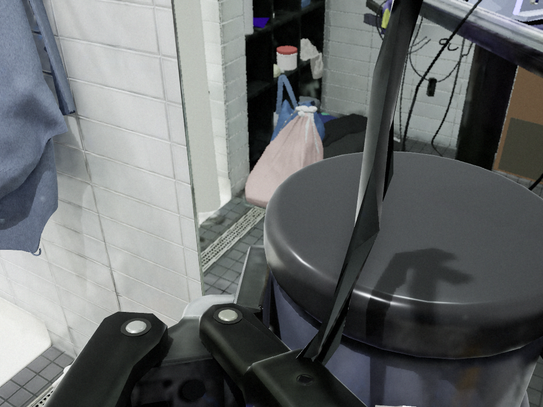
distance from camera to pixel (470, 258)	11.9 cm
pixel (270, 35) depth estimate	69.9 cm
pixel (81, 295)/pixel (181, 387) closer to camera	Pixel (181, 387)
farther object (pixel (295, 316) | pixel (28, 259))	Pixel (28, 259)
